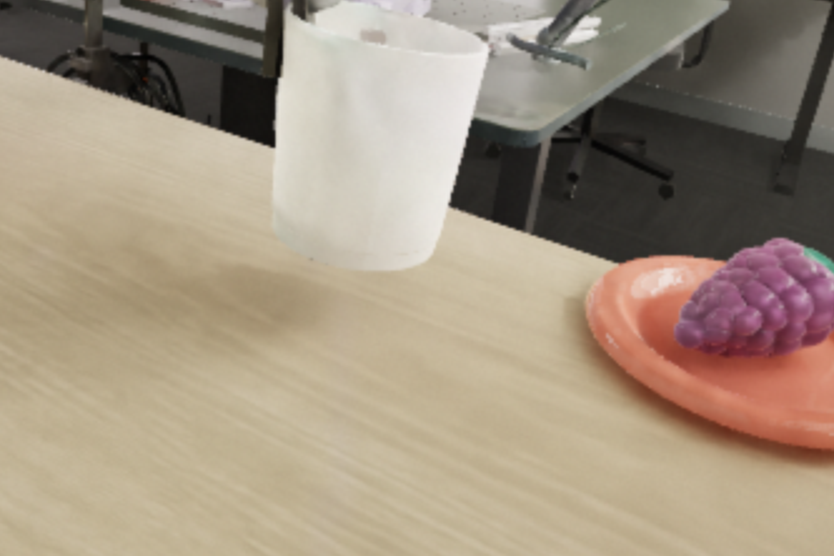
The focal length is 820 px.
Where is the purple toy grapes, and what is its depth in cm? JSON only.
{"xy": [765, 299], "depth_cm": 32.2}
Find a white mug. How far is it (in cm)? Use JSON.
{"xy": [376, 96], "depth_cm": 27.1}
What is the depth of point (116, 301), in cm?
31.9
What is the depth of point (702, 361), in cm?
33.3
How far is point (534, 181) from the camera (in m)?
1.747
